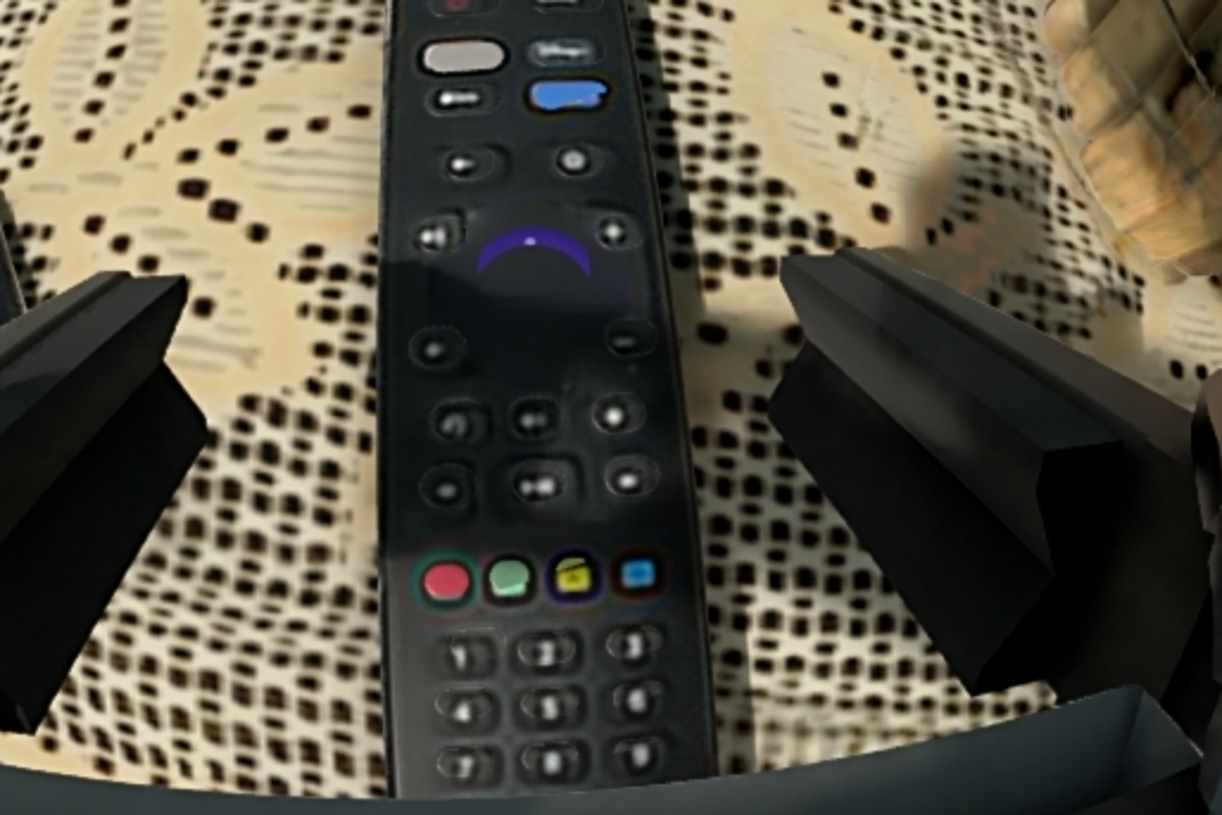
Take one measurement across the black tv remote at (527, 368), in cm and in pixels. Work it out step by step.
Real span ≈ 5.0 cm
Endpoints: (375, 378), (681, 359)
Span in pixels = √((681 - 375)² + (378 - 359)²) = 307 px
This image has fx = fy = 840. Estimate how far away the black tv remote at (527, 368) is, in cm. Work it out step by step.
Depth = focal length × real span / span in pixels = 840 × 5.0 / 307 = 13.7 cm
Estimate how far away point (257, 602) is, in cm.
13.8
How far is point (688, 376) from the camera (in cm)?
15.2
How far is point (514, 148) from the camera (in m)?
0.146
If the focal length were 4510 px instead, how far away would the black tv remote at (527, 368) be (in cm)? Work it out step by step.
Depth = focal length × real span / span in pixels = 4510 × 5.0 / 307 = 73.5 cm
